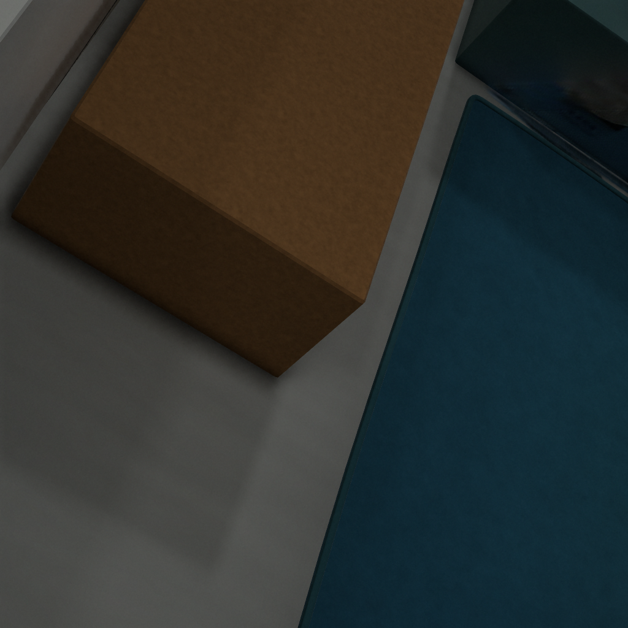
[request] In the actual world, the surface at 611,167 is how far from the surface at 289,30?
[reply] 30 cm
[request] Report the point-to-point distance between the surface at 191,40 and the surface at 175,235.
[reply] 9 cm
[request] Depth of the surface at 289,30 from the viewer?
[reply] 53 cm
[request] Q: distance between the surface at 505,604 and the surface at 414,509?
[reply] 6 cm
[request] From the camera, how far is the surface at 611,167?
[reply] 75 cm
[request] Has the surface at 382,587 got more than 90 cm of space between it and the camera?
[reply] no
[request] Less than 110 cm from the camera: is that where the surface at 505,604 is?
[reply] yes
